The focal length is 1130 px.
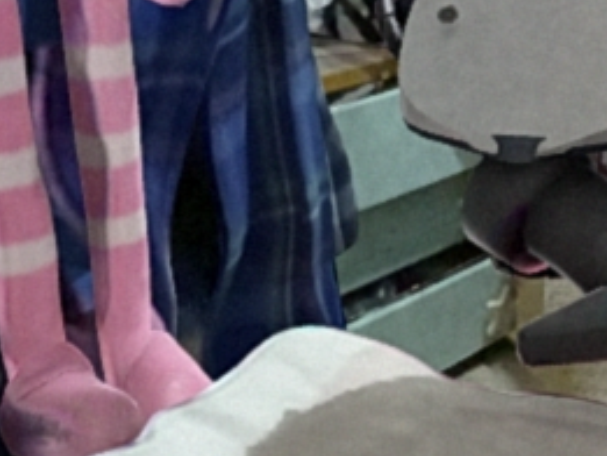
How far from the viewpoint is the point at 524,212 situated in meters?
0.239

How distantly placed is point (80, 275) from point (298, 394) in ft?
0.613

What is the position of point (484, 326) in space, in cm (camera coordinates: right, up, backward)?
(33.1, -17.9, -208.0)

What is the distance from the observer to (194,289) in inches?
29.67

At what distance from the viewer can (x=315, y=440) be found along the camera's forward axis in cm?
43.0

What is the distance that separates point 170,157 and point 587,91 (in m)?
0.448

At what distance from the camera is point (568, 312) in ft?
0.715

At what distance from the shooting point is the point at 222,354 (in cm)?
77.7

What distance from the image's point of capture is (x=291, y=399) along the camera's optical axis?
1.514 feet

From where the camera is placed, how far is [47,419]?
1.717 ft

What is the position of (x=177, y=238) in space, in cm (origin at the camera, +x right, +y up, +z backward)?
(-8.1, -0.7, -73.6)

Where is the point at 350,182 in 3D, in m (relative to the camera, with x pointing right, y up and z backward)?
(0.034, 0.033, -0.826)

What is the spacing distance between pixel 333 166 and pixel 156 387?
0.260 meters

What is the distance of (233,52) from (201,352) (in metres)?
0.215

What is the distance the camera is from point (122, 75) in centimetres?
53.2

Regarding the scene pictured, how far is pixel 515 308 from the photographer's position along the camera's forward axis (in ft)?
7.005

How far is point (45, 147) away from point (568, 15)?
420 millimetres
